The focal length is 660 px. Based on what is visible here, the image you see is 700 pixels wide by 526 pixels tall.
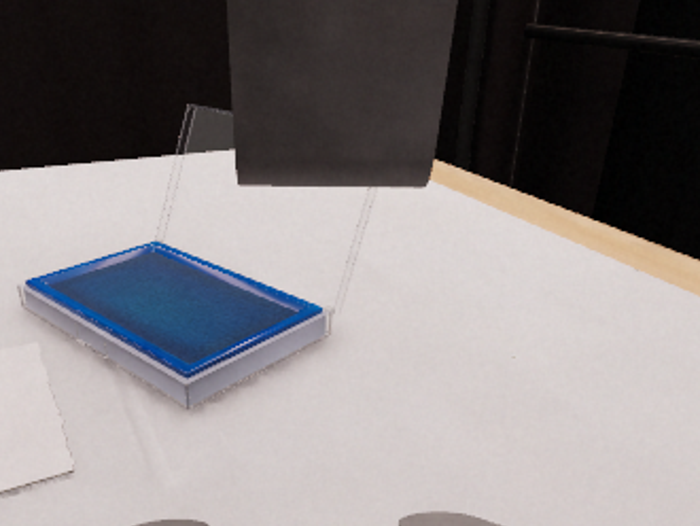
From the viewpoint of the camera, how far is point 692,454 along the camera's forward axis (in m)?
0.247

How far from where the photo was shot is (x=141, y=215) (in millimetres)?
478

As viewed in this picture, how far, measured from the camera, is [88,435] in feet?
0.777

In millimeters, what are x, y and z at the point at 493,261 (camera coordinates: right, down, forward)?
(86, 1, 419)

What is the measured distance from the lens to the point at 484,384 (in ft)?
0.935

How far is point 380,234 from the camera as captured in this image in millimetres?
458

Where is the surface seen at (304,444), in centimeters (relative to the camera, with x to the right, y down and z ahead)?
(-1.8, 6.8, 24.0)

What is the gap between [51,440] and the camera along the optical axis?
9.11 inches

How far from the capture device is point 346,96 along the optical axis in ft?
0.359

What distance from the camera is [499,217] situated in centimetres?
50.2

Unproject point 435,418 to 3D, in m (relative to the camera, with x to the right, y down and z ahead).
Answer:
(0.033, 0.063, 0.260)

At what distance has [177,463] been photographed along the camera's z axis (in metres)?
0.225

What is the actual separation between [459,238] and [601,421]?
0.208 meters
